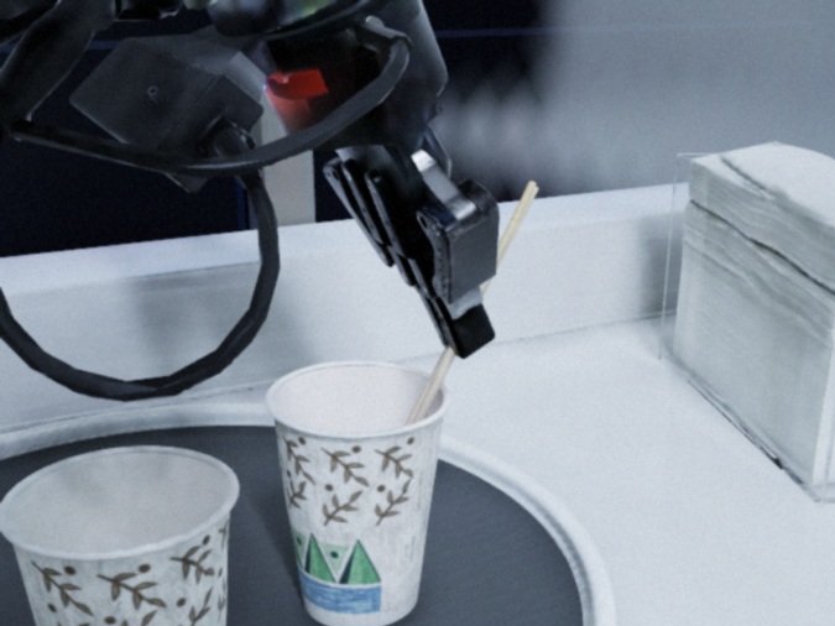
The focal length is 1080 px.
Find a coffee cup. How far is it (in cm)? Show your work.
Location: (118, 575)
Edges: (23, 578), (227, 578)
Size in the image = 227 − 23 = 204 px
Real size ≈ 7.5 cm
Distance from the camera = focal length × real size ÷ size in the image = 1080 × 7.5 ÷ 204 = 39.7 cm
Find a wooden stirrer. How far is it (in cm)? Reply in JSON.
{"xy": [432, 394], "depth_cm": 52.2}
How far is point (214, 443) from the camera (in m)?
0.723
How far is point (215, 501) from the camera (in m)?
0.452
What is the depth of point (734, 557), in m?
0.637
